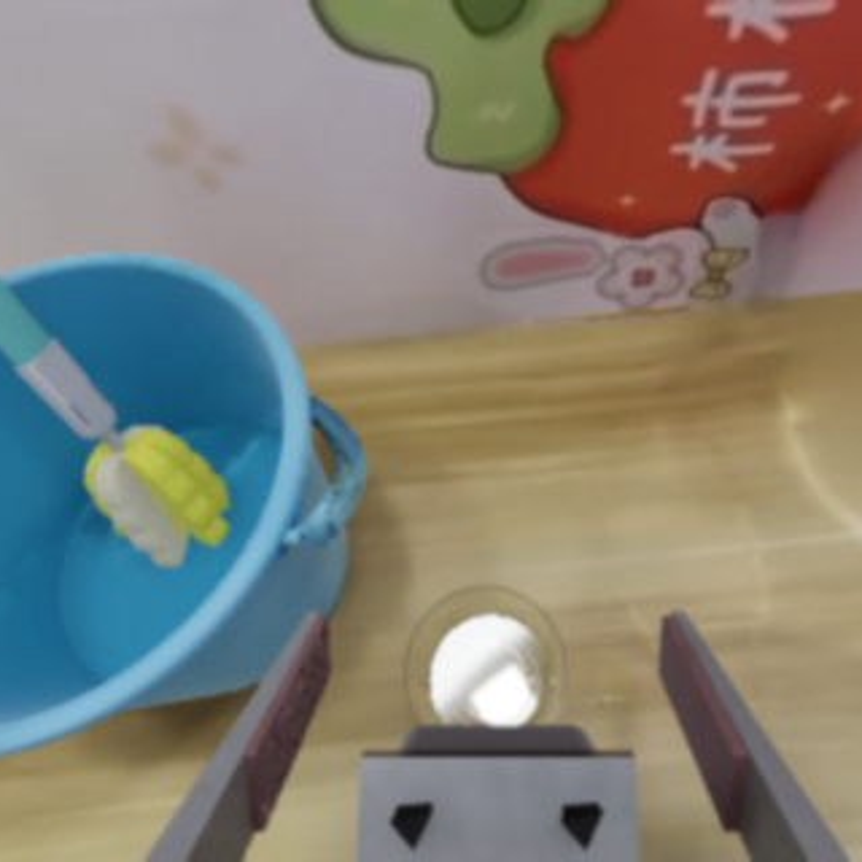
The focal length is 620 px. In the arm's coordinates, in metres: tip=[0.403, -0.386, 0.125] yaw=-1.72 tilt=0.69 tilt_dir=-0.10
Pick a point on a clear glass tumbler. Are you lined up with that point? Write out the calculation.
Clear glass tumbler: pixel (513, 664)
Where the gripper would land if lowered vertically: (508, 687)
Offset right in the image ≈ 0.002 m
Offset up in the image ≈ 0.011 m
Image right, in the arm's axes = (cos(yaw), sin(yaw)) = (cos(-1.72), sin(-1.72)) = (-0.149, -0.989)
Image up, in the arm's axes = (-sin(yaw), cos(yaw)) = (0.989, -0.149)
Move = offset right · image right + offset up · image up = 0.002 · (-0.149, -0.989) + 0.011 · (0.989, -0.149) = (0.011, -0.004) m
New position = tip + move = (0.403, -0.386) + (0.011, -0.004) = (0.414, -0.390) m
Length of the move = √(0.011² + (-0.004)²) = 0.012 m
Lined up (within 0.02 m)? 0.012 < 0.02, so yes
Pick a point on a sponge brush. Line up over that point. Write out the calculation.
Sponge brush: pixel (168, 483)
Where the gripper would land if lowered vertically: (508, 687)
Offset right in the image ≈ -0.174 m
Offset up in the image ≈ 0.095 m
Image right, in the arm's axes = (cos(yaw), sin(yaw)) = (cos(-1.72), sin(-1.72)) = (-0.149, -0.989)
Image up, in the arm's axes = (-sin(yaw), cos(yaw)) = (0.989, -0.149)
Move = offset right · image right + offset up · image up = -0.174 · (-0.149, -0.989) + 0.095 · (0.989, -0.149) = (0.120, 0.158) m
New position = tip + move = (0.403, -0.386) + (0.120, 0.158) = (0.523, -0.228) m
Length of the move = √(0.120² + 0.158²) = 0.198 m
Lined up before moving (within 0.02 m)? 0.198 ≥ 0.02, so no
